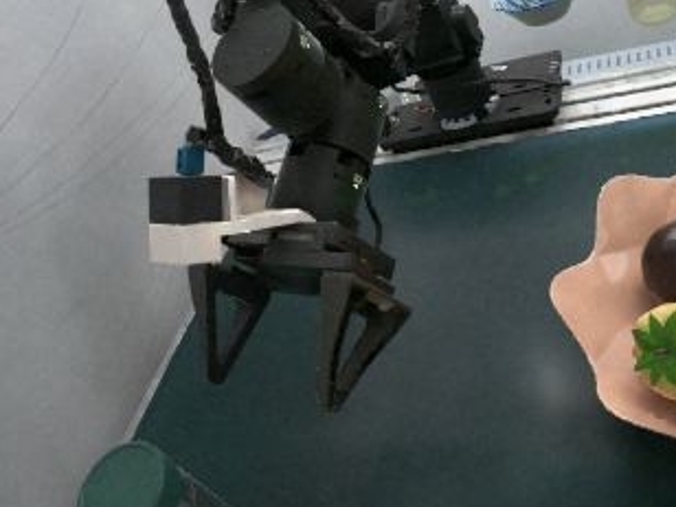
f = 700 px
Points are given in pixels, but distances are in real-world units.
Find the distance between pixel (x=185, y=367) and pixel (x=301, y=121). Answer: Around 332 mm.
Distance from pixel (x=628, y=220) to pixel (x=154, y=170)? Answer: Around 514 mm.
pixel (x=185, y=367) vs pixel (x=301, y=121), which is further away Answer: Pixel (x=185, y=367).
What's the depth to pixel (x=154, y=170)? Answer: Around 755 mm.
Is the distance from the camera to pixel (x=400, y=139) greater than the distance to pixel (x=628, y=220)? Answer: Yep.
